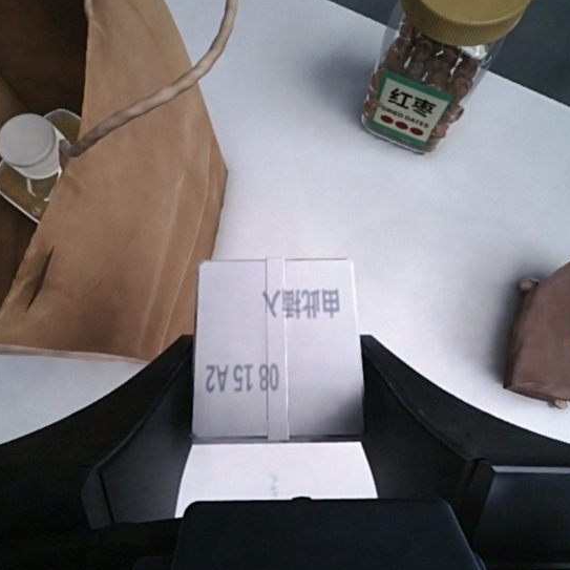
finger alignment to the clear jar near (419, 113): right by 14 cm and up by 8 cm
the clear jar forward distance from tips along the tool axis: 30 cm
